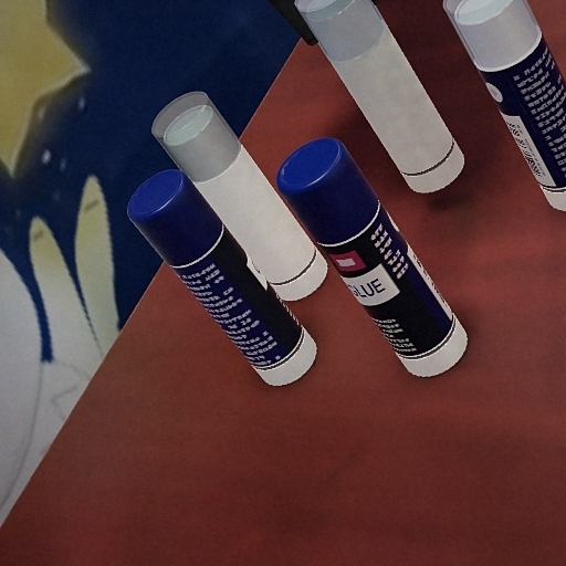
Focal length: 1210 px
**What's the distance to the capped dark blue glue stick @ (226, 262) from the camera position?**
0.429 m.

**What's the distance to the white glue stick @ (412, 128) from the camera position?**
0.459 m.

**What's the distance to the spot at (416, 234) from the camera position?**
0.486 m.

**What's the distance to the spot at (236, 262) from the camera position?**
0.432 m.

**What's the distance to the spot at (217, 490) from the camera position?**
0.444 m.

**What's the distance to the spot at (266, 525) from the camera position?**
0.418 m.

